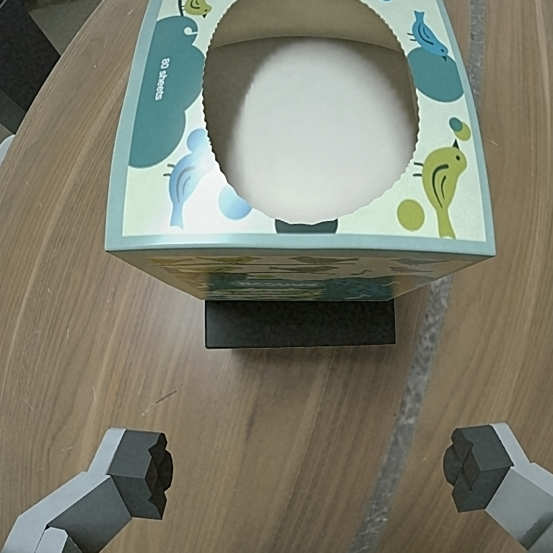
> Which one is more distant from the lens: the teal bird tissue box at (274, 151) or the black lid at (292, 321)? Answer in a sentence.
In this photo, of the teal bird tissue box at (274, 151) and the black lid at (292, 321), the more distant one is the black lid.
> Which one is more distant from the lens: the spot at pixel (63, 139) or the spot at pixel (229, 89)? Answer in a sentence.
In this photo, of the spot at pixel (63, 139) and the spot at pixel (229, 89), the more distant one is the spot at pixel (63, 139).
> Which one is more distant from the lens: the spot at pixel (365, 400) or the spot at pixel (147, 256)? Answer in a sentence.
In this photo, of the spot at pixel (365, 400) and the spot at pixel (147, 256), the more distant one is the spot at pixel (365, 400).
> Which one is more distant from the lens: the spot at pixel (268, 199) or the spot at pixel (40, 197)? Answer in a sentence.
In this photo, of the spot at pixel (268, 199) and the spot at pixel (40, 197), the more distant one is the spot at pixel (40, 197).
